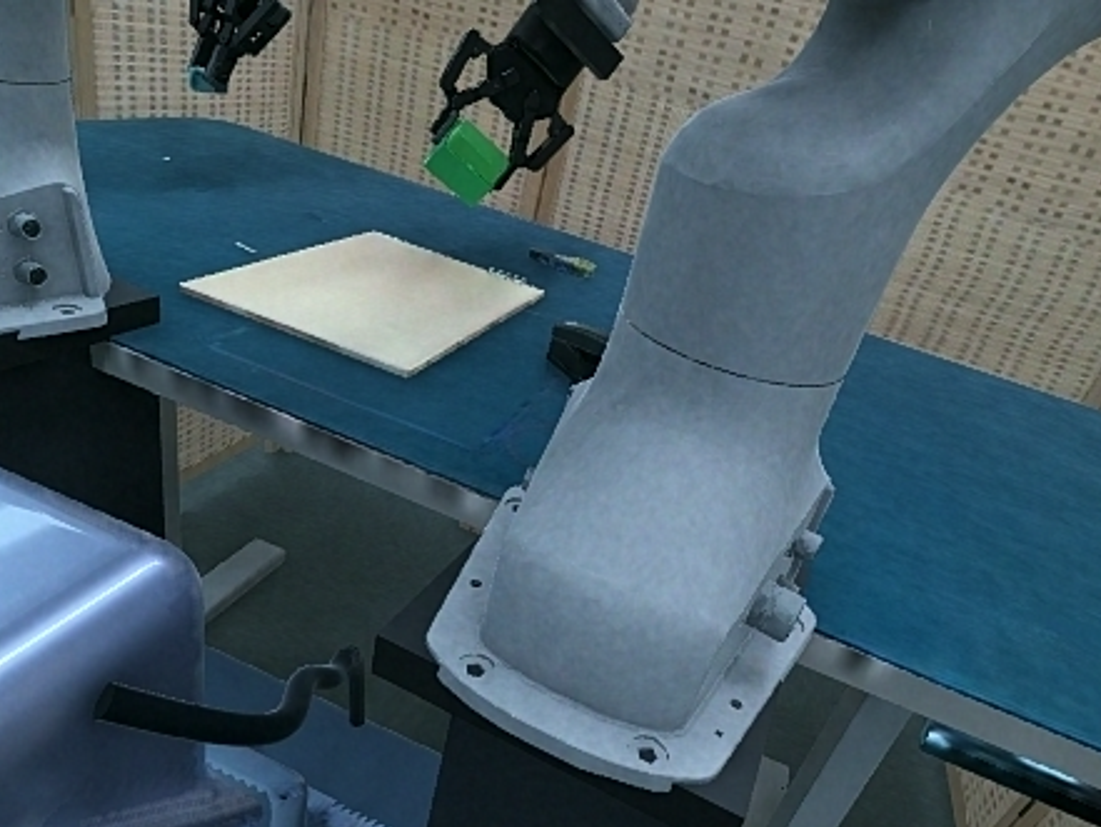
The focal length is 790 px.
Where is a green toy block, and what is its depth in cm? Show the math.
Location: (468, 158)
Edge pixels: (442, 139), (494, 186)
Size in the image = √((494 − 442)² + (186 − 139)²) = 70 px
Physical size ≈ 6.5 cm
Distance = focal length × physical size ÷ size in the image = 790 × 6.5 ÷ 70 = 73.4 cm
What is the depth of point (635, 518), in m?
0.325
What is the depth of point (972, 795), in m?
1.277
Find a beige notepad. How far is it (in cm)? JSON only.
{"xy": [320, 293], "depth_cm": 70.0}
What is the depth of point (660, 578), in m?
0.315
